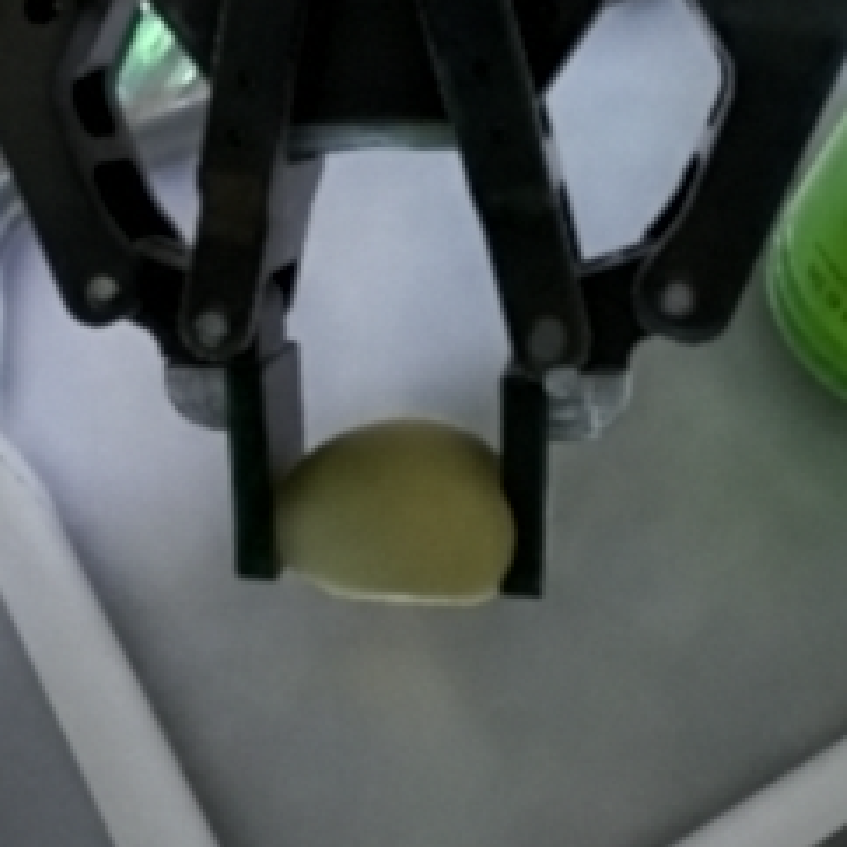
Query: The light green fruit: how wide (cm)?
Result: Around 3.8 cm.
